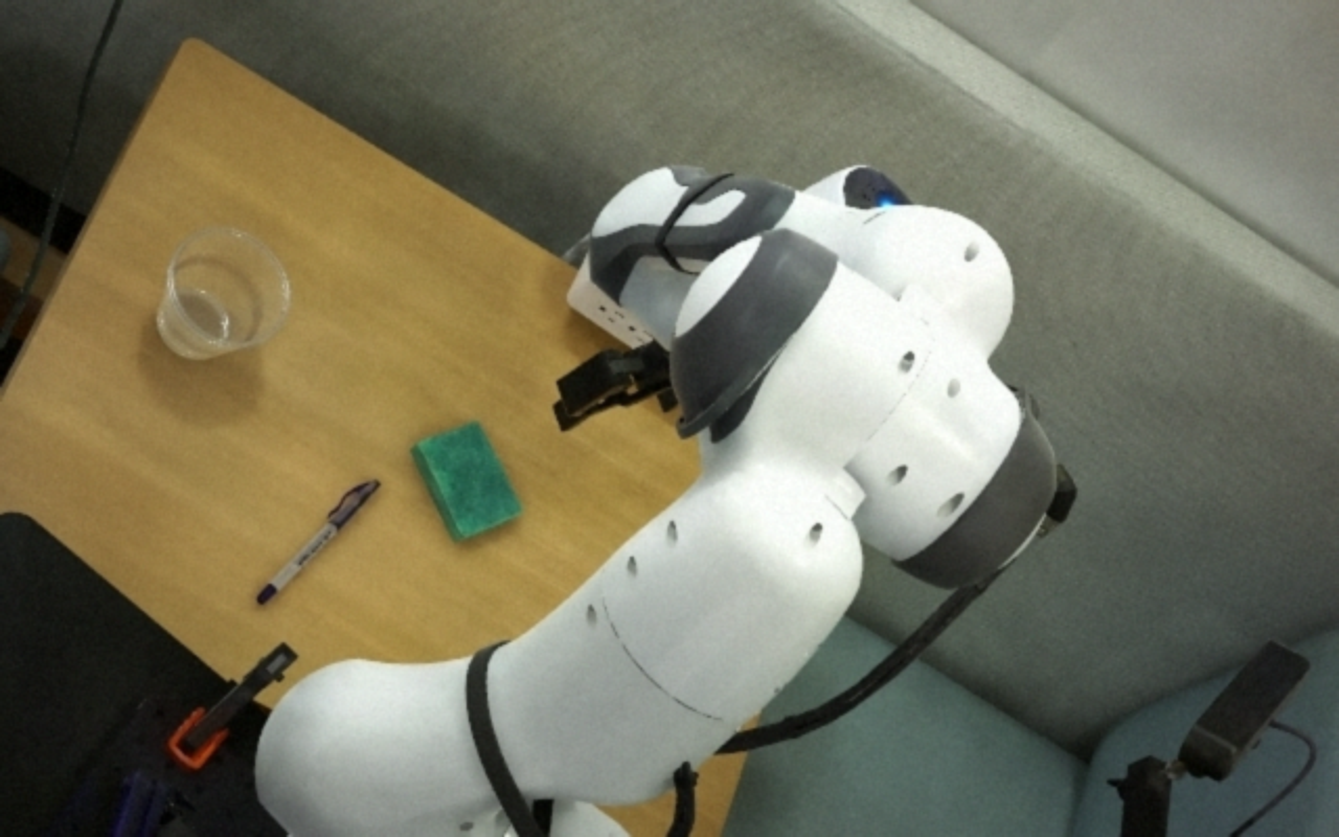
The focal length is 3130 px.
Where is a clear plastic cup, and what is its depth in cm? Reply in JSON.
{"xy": [187, 337], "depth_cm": 230.6}
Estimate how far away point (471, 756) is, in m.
1.61
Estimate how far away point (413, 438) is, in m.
2.43
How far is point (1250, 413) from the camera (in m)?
2.62
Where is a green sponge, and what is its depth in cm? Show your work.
Pixel: (475, 492)
Opposite edges: (444, 433), (489, 528)
Size in pixels = √((489 - 444)² + (528 - 433)²) = 105 px
Actual size ≈ 8.2 cm
Depth = focal length · actual size / size in pixels = 3130 · 8.2 / 105 = 244.4 cm
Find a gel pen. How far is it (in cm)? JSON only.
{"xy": [325, 530], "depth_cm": 235.2}
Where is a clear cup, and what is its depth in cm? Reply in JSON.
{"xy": [229, 281], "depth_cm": 236.4}
